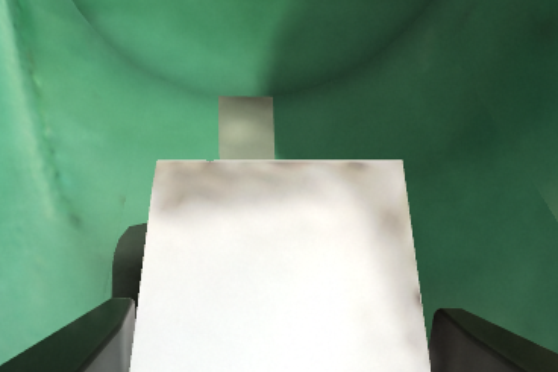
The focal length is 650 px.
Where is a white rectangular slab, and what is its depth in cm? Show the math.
Pixel: (246, 360)
Opposite edges: (138, 310), (424, 324)
Apparent size = sqrt((424 - 138)^2 + (324 - 310)^2) = 286 px
Real size: about 4.8 cm
Depth = focal length * real size / apparent size = 650 * 4.8 / 286 = 10.9 cm
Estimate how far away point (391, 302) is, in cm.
10.6
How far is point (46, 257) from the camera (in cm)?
17.5
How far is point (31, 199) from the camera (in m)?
0.182
